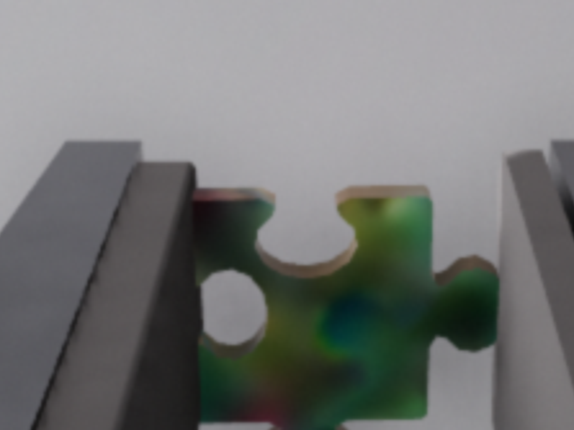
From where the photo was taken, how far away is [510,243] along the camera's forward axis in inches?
2.87

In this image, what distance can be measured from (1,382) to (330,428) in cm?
3.0

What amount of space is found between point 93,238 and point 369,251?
1.7 centimetres

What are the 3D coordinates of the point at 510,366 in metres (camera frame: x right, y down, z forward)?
(0.011, 0.008, 0.073)

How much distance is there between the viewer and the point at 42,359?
0.185 feet

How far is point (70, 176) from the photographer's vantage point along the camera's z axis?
7.5 cm

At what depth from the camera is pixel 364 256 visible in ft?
0.255

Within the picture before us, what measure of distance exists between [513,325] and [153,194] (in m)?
0.019

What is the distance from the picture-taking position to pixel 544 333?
0.060m

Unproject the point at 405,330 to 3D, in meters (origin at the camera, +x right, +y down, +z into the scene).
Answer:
(0.006, 0.006, 0.079)

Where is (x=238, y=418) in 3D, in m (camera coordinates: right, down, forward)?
(-0.003, 0.011, 0.081)

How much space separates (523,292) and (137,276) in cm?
1.8

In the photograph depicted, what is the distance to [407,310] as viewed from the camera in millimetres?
79

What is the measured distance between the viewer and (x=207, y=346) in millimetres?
80

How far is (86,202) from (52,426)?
0.068 ft

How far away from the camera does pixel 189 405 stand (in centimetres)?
7.5

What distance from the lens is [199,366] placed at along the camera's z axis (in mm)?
80
